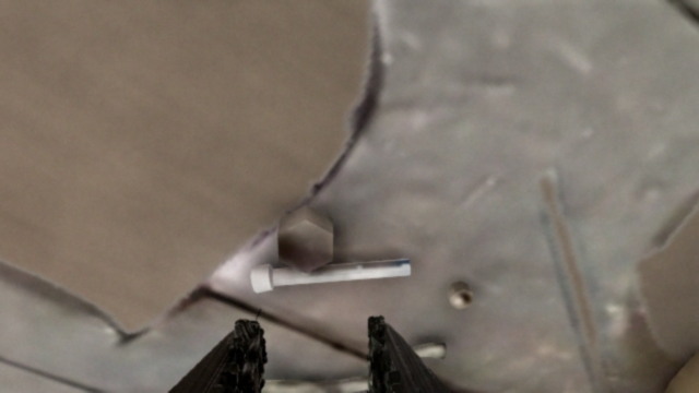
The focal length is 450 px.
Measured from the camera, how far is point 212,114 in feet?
0.392

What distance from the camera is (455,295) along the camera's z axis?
5.64 inches

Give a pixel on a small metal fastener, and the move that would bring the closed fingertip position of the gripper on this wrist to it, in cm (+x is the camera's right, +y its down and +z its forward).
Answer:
(463, 290), offset (4.4, -0.2, 4.6)

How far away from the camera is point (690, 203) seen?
0.453 feet

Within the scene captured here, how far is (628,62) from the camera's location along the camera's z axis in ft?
0.388

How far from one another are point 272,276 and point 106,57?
74mm

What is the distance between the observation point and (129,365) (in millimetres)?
157

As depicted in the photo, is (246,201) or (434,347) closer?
(246,201)

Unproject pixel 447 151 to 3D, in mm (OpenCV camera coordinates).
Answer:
(28, -13, 127)

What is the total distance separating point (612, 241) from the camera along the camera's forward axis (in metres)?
0.143

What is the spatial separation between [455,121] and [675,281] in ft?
0.324

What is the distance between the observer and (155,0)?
0.107 metres

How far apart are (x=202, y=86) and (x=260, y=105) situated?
0.015m

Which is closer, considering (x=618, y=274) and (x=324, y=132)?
(x=324, y=132)

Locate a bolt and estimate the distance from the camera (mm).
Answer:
(377,269), 138 mm

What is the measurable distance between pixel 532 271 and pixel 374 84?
8.1cm

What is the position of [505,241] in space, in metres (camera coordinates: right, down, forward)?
(0.049, 0.014, 0.141)

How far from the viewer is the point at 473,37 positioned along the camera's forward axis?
0.114 m

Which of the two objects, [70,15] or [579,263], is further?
[579,263]

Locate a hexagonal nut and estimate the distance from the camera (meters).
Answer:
[310, 238], 0.126 meters
